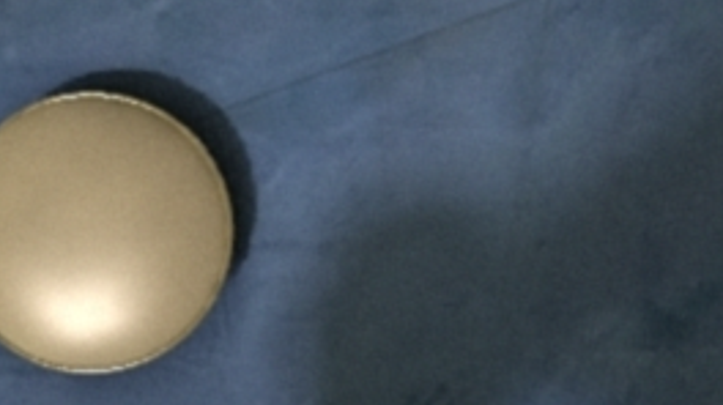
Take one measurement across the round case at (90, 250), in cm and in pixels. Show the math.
Actual size ≈ 5.7 cm
Opposite edges: (90, 90), (90, 374)
Size in pixels = 374 - 90 = 284 px
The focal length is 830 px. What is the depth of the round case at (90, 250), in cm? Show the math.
Distance = focal length × actual size / size in pixels = 830 × 5.7 / 284 = 16.7 cm
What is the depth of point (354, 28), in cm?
18.0
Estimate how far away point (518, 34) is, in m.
0.180
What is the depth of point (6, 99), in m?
0.179
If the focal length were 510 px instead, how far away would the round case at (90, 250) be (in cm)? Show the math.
Distance = focal length × actual size / size in pixels = 510 × 5.7 / 284 = 10.2 cm
